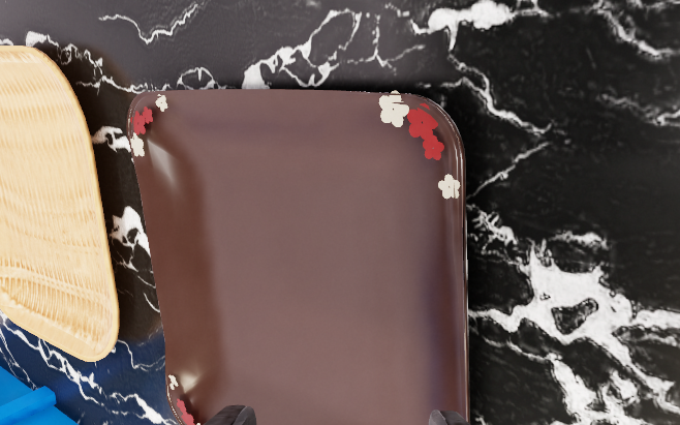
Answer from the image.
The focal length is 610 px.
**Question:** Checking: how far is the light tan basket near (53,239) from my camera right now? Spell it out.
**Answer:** four hundred twenty-two millimetres

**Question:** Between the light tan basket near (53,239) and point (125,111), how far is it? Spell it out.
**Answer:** one hundred thirty-seven millimetres

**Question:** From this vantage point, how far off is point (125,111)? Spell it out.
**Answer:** three hundred thirty-five millimetres

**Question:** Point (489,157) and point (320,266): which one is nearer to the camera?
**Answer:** point (489,157)

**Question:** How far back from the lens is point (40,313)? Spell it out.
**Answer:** four hundred fifty millimetres

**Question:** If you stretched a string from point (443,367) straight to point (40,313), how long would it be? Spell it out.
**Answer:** three hundred thirty-nine millimetres

